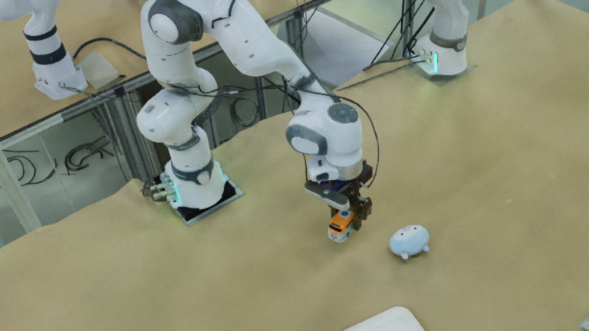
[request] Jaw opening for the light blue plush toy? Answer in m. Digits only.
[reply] 0.07
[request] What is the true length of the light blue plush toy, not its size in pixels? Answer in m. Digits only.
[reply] 0.11
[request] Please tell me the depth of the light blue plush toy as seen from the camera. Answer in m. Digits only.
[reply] 1.59
